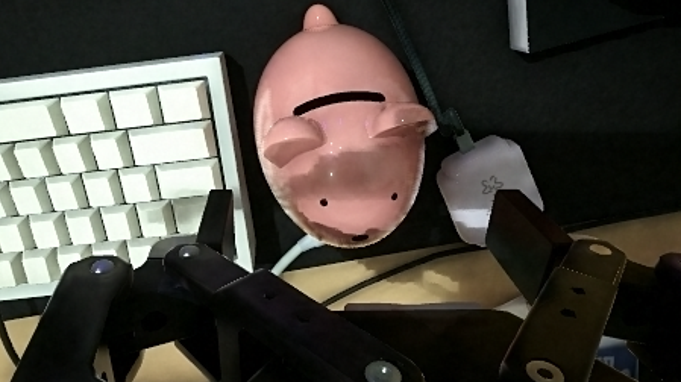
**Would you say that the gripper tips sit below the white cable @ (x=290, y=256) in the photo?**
Nope

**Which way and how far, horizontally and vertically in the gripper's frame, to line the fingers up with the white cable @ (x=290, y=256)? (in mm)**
Left 22 millimetres / down 84 millimetres

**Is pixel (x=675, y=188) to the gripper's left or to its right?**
Right

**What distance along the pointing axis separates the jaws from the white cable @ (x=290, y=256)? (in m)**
0.096 metres

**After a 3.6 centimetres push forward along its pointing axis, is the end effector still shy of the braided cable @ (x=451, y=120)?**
Yep

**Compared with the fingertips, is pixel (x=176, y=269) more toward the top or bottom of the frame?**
Bottom

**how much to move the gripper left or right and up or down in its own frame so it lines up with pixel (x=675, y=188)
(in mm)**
Right 209 millimetres / down 43 millimetres

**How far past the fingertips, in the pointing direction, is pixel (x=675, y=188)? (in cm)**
10.2 centimetres

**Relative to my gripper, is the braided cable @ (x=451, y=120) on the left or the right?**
Right

